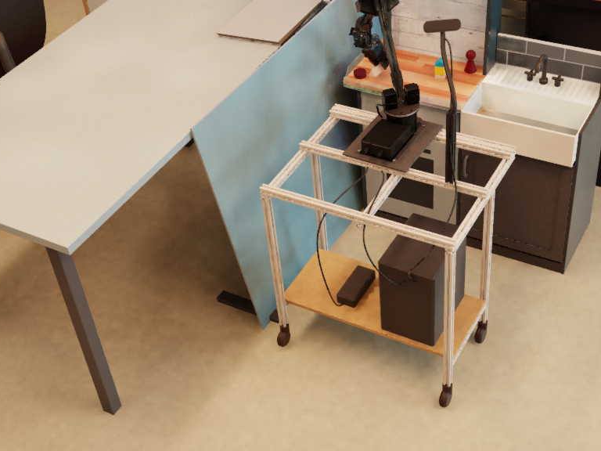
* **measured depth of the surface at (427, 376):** 2.7m.
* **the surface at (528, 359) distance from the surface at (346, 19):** 1.2m.
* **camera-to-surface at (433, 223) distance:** 2.5m.
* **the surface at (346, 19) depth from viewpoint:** 3.0m.
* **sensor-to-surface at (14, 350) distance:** 2.9m.
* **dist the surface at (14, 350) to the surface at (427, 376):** 1.3m.
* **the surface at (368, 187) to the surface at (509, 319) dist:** 0.7m.
